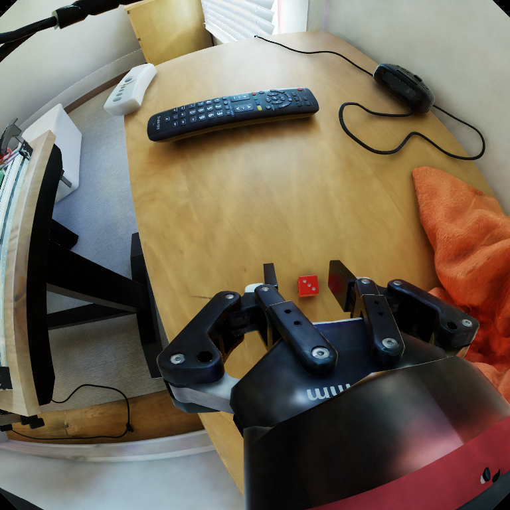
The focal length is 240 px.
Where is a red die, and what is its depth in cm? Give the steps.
Location: (310, 281)
Edge pixels: (307, 275), (308, 296)
Span in the image = √((308 − 307)² + (296 − 275)²) = 21 px
Physical span ≈ 1.7 cm
Depth = focal length × physical span / span in the image = 240 × 1.7 / 21 = 19.4 cm
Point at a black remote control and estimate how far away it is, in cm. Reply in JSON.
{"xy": [231, 111], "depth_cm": 24.4}
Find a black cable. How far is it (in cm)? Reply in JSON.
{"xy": [395, 151], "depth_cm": 23.5}
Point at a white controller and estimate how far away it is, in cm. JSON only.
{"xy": [133, 96], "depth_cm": 27.6}
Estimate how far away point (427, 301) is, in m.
0.096
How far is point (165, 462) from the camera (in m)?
0.583
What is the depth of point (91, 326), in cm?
95.1
